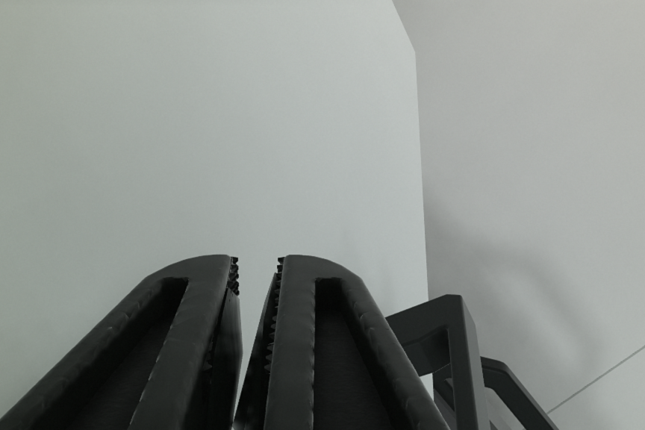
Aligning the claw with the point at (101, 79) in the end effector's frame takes 3 cm left and 1 cm up.
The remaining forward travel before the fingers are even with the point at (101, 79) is 6 cm.
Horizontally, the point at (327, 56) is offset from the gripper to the right.
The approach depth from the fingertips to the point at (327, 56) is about 26 cm.
